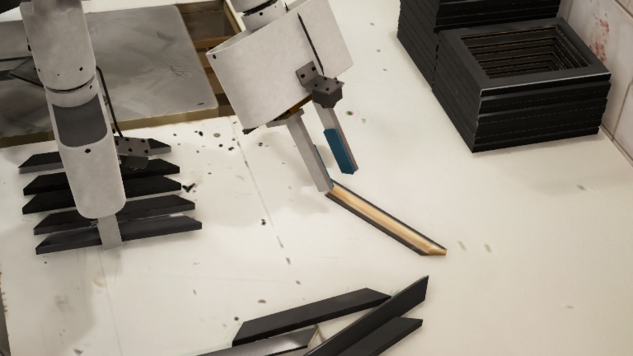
Measure the spot at (339, 274) to the spot at (32, 242), straight line. Use m. Format: JSON
=> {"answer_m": 0.32}
please estimate depth for the spot at (136, 51)
Use m. Format: JSON
=> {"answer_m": 1.36}
From where this photo was taken, how far away is the spot at (15, 69)? Use m. Format: JSON
=> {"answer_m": 1.30}
How distant is the spot at (136, 51) from the spot at (176, 119)? Use m. Format: JSON
=> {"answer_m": 0.14}
which of the spot at (339, 274) and the spot at (176, 119) does the camera see from farther away
Format: JSON
=> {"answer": "spot at (176, 119)"}
How far is the spot at (583, 261) from where the picture was taken? Use m. Format: JSON
=> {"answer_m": 1.14}
Kindly provide the distance between the spot at (583, 261) and the spot at (367, 140). Use m. Format: JSON
=> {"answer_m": 0.29}
Which is nearer in depth, the spot at (32, 242) or the spot at (367, 140)? Format: JSON
=> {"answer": "spot at (32, 242)"}
